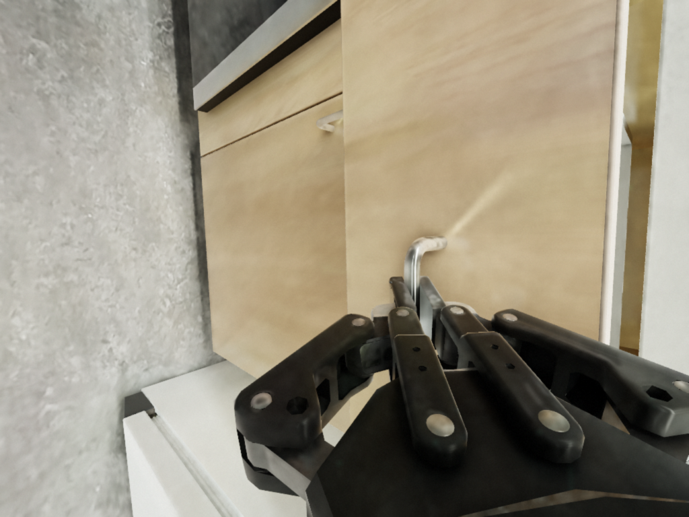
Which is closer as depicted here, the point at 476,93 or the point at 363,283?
the point at 476,93

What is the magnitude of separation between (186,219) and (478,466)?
86.2cm

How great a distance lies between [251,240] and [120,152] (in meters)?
0.401

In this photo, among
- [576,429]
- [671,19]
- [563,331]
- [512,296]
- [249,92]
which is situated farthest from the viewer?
[249,92]

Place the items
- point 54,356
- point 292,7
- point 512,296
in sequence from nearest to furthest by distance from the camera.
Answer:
point 512,296 → point 292,7 → point 54,356

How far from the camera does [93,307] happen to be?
680mm

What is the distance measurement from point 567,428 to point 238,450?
57.4 centimetres

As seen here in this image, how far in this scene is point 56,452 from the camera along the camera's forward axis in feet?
2.131

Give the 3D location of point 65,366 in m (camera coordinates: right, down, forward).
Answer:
(-0.576, 0.223, 0.653)

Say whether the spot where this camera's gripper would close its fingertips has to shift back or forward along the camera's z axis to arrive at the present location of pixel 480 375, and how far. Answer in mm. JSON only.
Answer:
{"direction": "back", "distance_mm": 76}

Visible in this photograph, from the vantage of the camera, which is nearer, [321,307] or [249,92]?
[321,307]

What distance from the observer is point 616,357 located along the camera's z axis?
96mm

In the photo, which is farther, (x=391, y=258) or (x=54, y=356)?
(x=54, y=356)

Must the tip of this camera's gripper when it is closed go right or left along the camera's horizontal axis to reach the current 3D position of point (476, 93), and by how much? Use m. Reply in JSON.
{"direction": "right", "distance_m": 0.032}

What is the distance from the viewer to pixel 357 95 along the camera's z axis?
0.212 meters

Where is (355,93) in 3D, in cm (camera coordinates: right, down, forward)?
(0.7, -11.1, 21.3)

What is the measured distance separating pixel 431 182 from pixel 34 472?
930mm

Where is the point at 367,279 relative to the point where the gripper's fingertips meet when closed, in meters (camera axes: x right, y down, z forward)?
(-0.019, -0.004, 0.048)

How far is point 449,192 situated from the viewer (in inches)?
6.76

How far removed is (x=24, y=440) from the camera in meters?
0.616

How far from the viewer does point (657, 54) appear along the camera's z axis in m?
0.283

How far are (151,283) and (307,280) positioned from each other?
494mm

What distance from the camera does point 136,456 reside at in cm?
55.7

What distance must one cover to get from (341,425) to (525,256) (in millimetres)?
389

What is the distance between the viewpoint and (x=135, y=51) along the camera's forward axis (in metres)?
0.709

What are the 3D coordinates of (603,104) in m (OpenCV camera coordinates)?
(0.102, -0.060, 0.124)

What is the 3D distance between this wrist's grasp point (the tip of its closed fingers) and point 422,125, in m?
0.096
